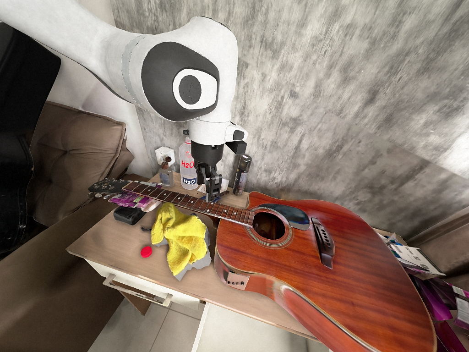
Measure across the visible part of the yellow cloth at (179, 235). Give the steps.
Real size ≈ 23.1 cm
Opposite edges: (160, 206), (201, 268)
Size in pixels = √((201 − 160)² + (268 − 206)²) = 74 px
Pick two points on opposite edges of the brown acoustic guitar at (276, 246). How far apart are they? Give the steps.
Real size ≈ 36.0 cm
Opposite edges: (249, 291), (306, 199)
Size in pixels = √((306 − 249)² + (291 − 199)²) = 108 px
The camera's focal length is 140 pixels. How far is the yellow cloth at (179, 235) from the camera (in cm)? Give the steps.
Distance = focal length × real size ÷ size in pixels = 140 × 23.1 ÷ 74 = 43.7 cm
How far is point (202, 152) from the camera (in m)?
0.301
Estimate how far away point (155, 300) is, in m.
0.428
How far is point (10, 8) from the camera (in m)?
0.131
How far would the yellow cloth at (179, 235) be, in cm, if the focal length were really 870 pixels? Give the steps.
Distance = focal length × real size ÷ size in pixels = 870 × 23.1 ÷ 74 = 271.6 cm
